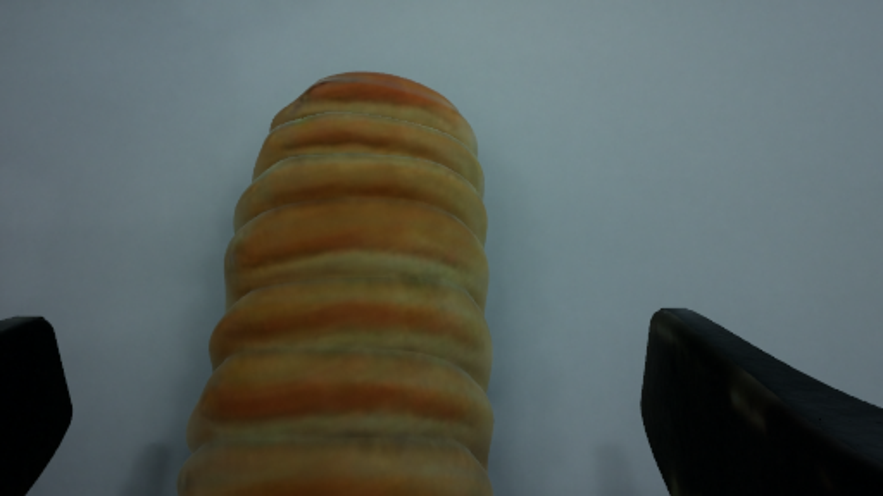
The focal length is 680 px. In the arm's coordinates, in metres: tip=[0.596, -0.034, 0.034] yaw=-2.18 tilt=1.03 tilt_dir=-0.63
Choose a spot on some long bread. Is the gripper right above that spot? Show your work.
Long bread: pixel (380, 238)
Going straight down, the gripper lands at: (359, 393)
Gap right in the image ≈ 0.001 m
Gap up in the image ≈ 0.036 m
Image right, in the arm's axes = (cos(yaw), sin(yaw)) = (cos(-2.18), sin(-2.18)) = (-0.572, -0.820)
Image up, in the arm's axes = (-sin(yaw), cos(yaw)) = (0.820, -0.572)
Move = gap right * image right + gap up * image up = 0.001 * (-0.572, -0.820) + 0.036 * (0.820, -0.572) = (0.029, -0.021) m
Goal = tip + move = (0.596, -0.034) + (0.029, -0.021) = (0.625, -0.055) m
Distance to move = sqrt(0.029^2 + (-0.021)^2) = 0.036 m
Lined up (within 0.02 m)? 0.036 >= 0.02, so no
